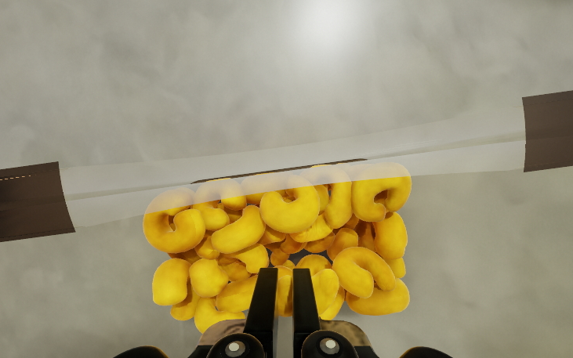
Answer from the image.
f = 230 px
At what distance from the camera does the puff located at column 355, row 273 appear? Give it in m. 0.11 m.
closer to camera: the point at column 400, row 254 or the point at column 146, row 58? The point at column 400, row 254.
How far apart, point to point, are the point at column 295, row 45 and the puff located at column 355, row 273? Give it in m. 0.15 m.
